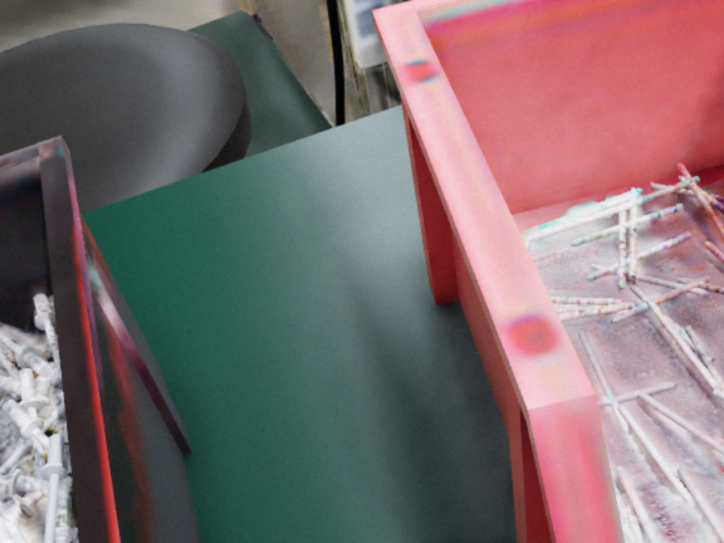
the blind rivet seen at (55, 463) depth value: 0.155 m
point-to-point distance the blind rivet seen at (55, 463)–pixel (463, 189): 0.088 m
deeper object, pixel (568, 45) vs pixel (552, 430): pixel (568, 45)
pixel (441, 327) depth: 0.225 m
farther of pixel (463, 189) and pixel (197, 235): pixel (197, 235)
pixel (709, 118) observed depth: 0.234 m
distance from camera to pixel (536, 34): 0.207 m
